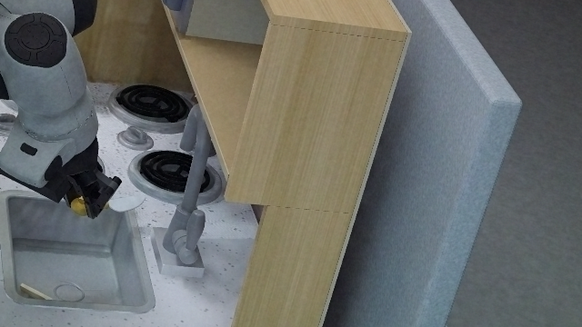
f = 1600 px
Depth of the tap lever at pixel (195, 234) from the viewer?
2.02m
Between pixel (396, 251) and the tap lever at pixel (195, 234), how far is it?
0.25m
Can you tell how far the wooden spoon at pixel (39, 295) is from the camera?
2.05m
